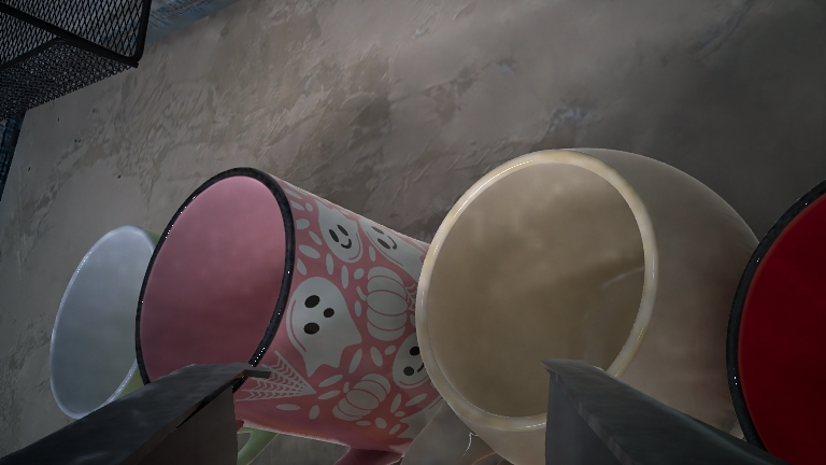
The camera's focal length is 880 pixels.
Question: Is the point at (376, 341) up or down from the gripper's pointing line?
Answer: Down

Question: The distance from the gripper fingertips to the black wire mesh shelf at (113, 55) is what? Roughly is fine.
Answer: 0.43 meters

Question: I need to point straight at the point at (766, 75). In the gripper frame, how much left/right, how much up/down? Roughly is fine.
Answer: Right 0.13 meters / down 0.02 meters

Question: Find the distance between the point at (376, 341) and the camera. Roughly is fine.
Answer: 0.30 meters

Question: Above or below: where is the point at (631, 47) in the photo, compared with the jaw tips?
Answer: Above

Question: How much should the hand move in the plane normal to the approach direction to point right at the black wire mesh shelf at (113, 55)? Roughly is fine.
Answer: Left 0.16 meters / down 0.05 meters

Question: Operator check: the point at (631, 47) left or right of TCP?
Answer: Right

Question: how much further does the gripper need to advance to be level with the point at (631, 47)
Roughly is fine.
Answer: 0.28 meters

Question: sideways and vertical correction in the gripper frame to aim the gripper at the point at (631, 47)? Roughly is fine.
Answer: Right 0.09 meters / down 0.02 meters

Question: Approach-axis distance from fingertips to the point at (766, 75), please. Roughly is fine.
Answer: 0.23 meters

